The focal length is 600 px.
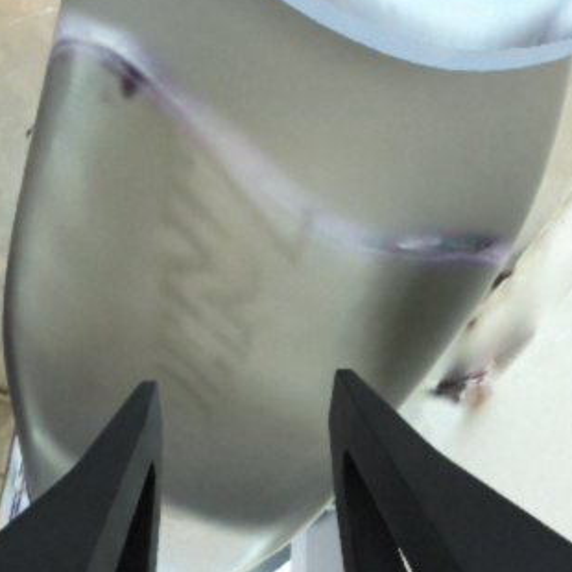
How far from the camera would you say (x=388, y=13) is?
0.452 ft

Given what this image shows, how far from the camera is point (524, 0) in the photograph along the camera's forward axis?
124 millimetres

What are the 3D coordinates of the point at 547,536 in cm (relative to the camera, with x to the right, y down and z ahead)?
(2.8, 2.6, 5.6)

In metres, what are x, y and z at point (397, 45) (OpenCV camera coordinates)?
(0.030, -0.064, 0.149)

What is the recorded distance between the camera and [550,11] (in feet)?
0.408

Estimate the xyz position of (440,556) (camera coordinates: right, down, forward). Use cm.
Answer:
(1.7, 2.8, 5.7)

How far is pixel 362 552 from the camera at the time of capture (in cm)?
9.1

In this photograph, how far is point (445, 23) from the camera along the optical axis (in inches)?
5.35

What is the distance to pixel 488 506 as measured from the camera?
0.062 m

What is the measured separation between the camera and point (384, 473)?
76 millimetres

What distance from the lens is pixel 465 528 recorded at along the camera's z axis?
0.191 feet

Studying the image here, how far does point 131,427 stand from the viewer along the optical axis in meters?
0.086
